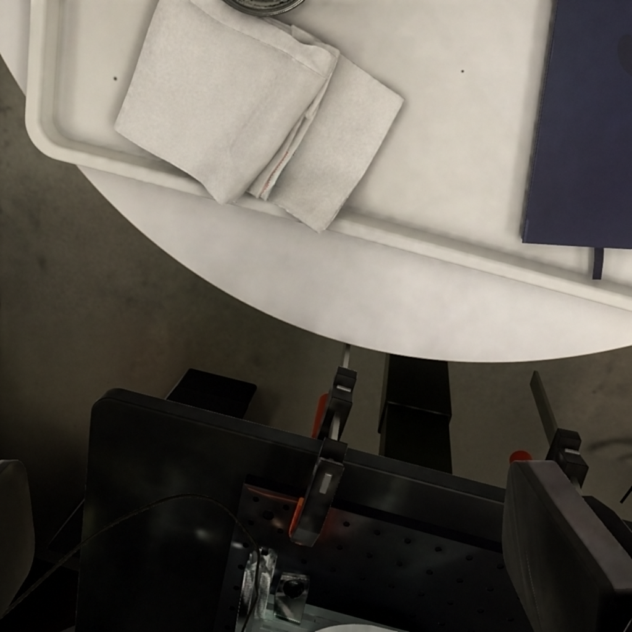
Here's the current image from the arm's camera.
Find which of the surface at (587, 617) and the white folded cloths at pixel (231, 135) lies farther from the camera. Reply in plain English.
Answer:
Of the surface at (587, 617) and the white folded cloths at pixel (231, 135), the more remote from the camera is the white folded cloths at pixel (231, 135).
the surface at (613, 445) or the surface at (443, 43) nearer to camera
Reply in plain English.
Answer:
In the depth comparison of the surface at (613, 445) and the surface at (443, 43), the closer one is the surface at (443, 43).
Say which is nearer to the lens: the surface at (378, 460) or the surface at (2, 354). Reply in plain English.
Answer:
Of the surface at (2, 354) and the surface at (378, 460), the one nearer the lens is the surface at (378, 460).
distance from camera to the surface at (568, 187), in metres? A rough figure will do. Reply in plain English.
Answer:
The range from the camera to the surface at (568, 187) is 0.53 m.
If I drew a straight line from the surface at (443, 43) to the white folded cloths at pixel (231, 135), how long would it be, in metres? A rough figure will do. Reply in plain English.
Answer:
Taking depth into account, the surface at (443, 43) and the white folded cloths at pixel (231, 135) are 0.19 m apart.
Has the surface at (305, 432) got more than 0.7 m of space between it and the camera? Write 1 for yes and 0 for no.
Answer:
1
